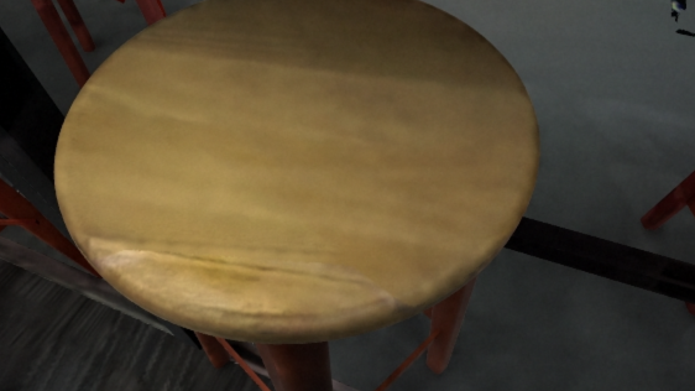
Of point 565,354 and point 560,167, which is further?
point 560,167

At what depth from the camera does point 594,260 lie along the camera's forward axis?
710mm

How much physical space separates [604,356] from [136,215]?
0.900m

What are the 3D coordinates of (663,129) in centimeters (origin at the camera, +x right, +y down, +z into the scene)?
(84.1, -17.6, 121.8)

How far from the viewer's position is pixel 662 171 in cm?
113.0

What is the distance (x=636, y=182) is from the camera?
43.64 inches

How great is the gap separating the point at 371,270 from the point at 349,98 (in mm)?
137

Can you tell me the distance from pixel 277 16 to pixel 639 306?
92.3 centimetres

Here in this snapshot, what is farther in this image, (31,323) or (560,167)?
(560,167)

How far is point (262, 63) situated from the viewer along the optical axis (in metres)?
0.346

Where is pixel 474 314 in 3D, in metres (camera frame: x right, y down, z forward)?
(0.254, 0.239, 0.901)

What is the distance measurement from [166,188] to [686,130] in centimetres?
139.3

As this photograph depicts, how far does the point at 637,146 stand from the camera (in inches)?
46.42

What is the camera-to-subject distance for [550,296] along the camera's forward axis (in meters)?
0.927

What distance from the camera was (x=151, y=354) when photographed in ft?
2.770

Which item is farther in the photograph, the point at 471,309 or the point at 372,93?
the point at 471,309

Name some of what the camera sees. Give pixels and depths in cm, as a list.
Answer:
- wooden stool (383, 123): 30.8 cm

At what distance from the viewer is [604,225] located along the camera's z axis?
103.2cm
